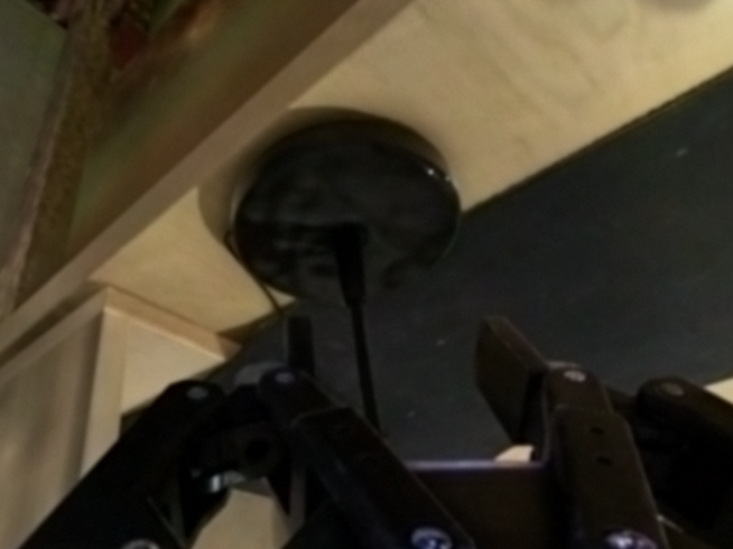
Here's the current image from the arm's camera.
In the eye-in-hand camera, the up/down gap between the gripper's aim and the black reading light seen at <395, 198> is 0.022 m up.
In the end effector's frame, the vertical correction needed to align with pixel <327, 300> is 0.048 m down.
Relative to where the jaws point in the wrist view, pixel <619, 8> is 0.102 m up.
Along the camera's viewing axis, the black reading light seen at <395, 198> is 0.277 m out.
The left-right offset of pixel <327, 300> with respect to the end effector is 0.008 m left.
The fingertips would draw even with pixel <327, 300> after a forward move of 0.168 m.
